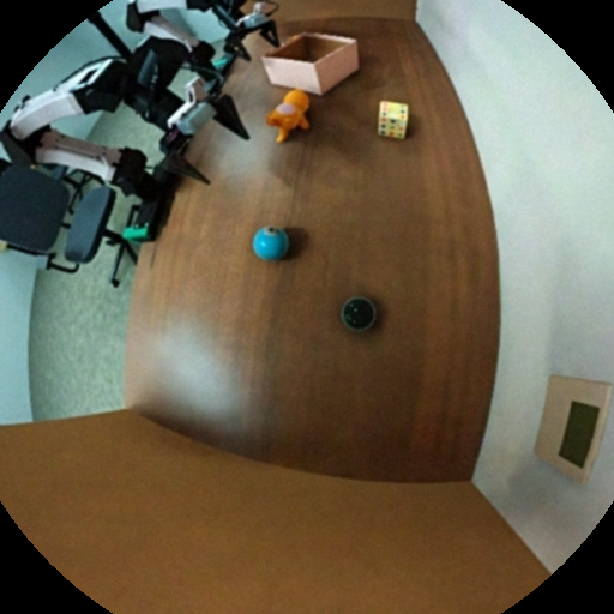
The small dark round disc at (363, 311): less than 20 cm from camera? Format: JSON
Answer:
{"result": false}
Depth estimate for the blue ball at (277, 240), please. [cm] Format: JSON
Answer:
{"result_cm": 38.8}
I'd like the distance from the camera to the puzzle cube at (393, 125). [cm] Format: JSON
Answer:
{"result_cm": 39.4}
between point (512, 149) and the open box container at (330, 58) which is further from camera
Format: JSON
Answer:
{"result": "open box container at (330, 58)"}
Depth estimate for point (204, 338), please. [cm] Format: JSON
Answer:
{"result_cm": 44.8}
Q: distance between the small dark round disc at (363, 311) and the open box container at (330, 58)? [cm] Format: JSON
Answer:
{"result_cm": 60.6}
